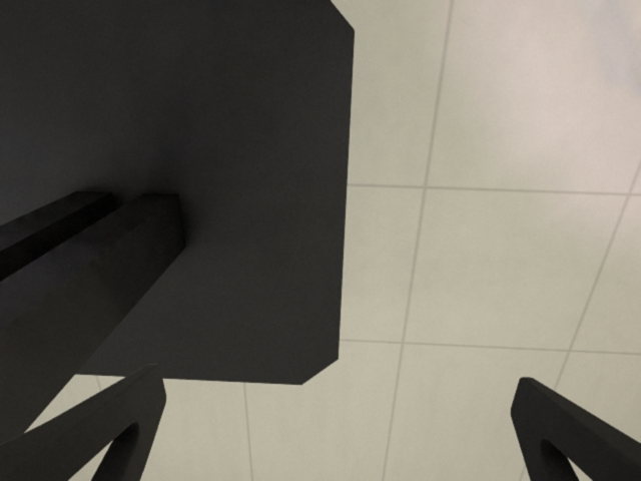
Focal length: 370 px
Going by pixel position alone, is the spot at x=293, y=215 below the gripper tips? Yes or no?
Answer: no
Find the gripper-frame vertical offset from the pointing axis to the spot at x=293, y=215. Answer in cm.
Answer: 10.0 cm down
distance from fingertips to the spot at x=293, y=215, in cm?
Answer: 42.2 cm
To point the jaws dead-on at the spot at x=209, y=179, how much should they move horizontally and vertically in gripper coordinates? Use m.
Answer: 0.171 m left, then 0.050 m down
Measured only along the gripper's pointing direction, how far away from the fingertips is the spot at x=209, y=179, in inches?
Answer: 16.0 in
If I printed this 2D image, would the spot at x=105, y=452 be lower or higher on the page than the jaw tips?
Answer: lower
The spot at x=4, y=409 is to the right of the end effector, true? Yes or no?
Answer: no
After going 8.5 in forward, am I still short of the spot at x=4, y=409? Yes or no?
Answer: no
